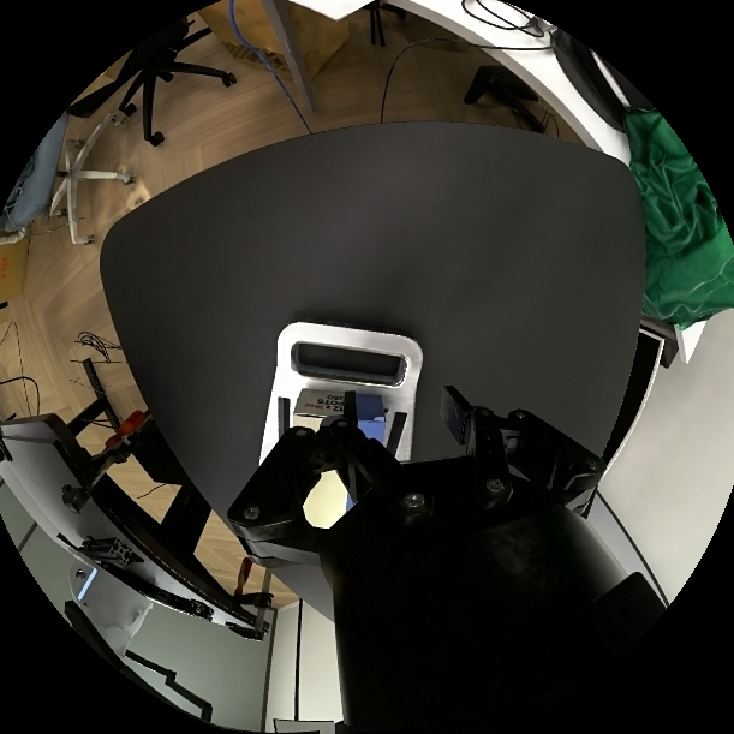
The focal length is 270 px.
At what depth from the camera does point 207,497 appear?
339 mm

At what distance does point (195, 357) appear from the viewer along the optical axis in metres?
0.243

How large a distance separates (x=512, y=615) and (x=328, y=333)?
0.211 metres

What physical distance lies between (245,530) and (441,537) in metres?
0.056

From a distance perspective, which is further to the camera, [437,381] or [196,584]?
[196,584]

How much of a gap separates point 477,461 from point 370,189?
210 millimetres

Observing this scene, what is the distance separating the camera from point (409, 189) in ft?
0.620

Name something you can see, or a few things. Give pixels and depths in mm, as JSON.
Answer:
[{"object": "silver metal plate", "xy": [350, 338], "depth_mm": 220}, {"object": "black chair", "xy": [157, 137], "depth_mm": 567}]

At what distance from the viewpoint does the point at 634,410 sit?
591 millimetres

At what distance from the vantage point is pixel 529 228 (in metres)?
0.201

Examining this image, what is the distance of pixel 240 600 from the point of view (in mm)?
426

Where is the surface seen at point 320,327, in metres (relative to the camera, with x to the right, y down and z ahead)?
(-0.038, -0.032, 0.215)

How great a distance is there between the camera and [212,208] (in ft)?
0.605

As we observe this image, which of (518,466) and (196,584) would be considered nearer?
(518,466)

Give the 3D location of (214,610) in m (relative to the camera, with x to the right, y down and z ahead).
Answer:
(-0.303, 0.494, 0.319)

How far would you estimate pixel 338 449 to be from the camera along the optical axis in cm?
11.6

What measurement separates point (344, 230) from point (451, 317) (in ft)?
0.403
